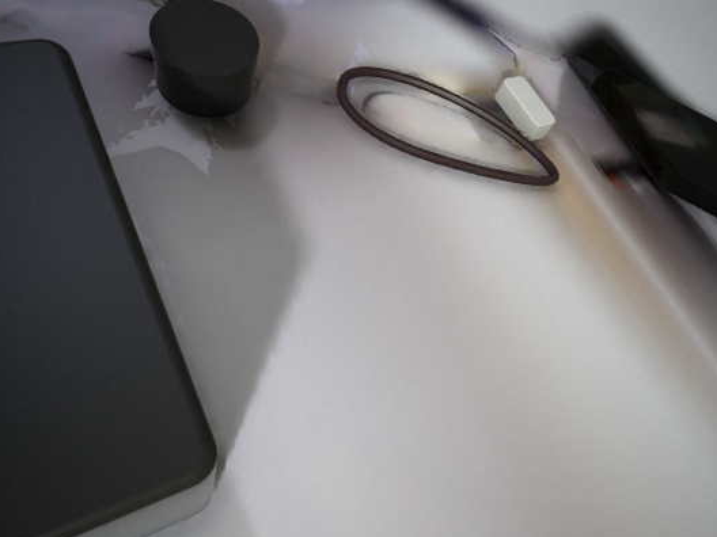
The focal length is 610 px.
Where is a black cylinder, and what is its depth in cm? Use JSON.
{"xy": [182, 35], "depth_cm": 24.1}
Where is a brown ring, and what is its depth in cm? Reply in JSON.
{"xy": [447, 94], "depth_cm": 30.0}
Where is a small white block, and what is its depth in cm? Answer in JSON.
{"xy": [519, 96], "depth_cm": 30.2}
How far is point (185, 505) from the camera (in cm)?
16.2
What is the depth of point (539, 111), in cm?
30.1
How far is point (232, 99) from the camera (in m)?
0.254
